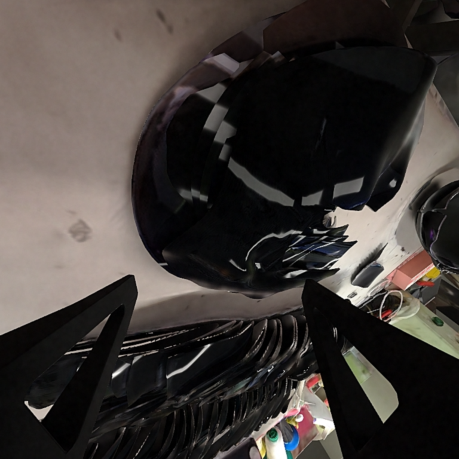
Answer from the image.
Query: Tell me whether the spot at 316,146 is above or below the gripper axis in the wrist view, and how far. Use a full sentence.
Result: For the arm to point straight at the spot at 316,146, its up/down shift in the gripper's own frame is 67 millimetres up.
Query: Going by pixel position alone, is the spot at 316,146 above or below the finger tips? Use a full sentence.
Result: In the picture, the spot at 316,146 is above the finger tips.
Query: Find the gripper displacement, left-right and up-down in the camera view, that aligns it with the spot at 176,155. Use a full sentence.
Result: Depth aside, aligning with the spot at 176,155 needs a move of 25 millimetres left and 60 millimetres up.
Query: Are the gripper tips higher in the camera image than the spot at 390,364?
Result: Yes.
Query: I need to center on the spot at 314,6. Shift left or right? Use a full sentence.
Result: For alignment with the spot at 314,6, the direction of travel is right.
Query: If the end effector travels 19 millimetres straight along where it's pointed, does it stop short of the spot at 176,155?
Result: yes
